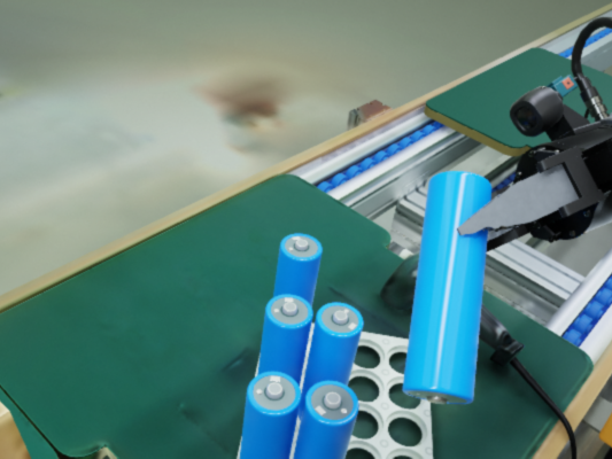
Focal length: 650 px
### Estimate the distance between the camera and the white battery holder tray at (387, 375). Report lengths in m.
0.670

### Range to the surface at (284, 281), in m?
0.618

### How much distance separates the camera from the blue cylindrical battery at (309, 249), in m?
0.609

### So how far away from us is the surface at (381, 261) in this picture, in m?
0.839

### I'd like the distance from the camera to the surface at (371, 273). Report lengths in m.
0.818

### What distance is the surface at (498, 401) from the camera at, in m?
0.684

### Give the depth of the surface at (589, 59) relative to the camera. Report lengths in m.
1.650

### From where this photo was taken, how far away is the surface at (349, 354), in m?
0.545

